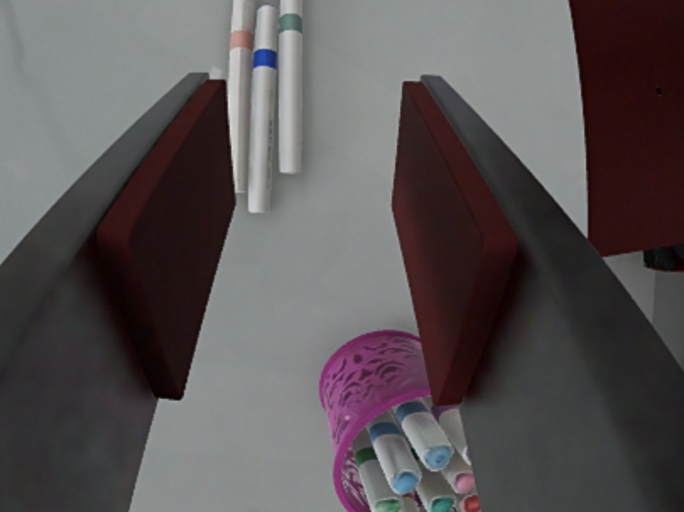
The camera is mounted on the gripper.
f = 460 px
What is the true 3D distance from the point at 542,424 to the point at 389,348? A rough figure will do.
Looks like 23 cm.
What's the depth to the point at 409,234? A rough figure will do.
Estimated at 6 cm.
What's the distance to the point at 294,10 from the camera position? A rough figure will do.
It's 24 cm away.
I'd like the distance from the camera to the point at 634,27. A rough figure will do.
Its depth is about 38 cm.
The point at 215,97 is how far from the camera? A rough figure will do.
Looks like 6 cm.
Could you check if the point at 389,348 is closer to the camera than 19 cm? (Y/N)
N.
